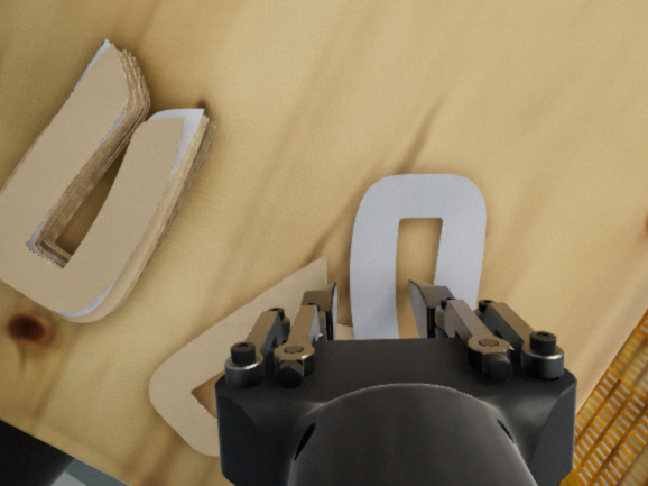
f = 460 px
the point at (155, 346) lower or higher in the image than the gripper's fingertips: lower
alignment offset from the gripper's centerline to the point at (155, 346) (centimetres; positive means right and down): [-11.6, 3.5]
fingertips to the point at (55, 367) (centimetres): 17.9
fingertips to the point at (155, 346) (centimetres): 12.1
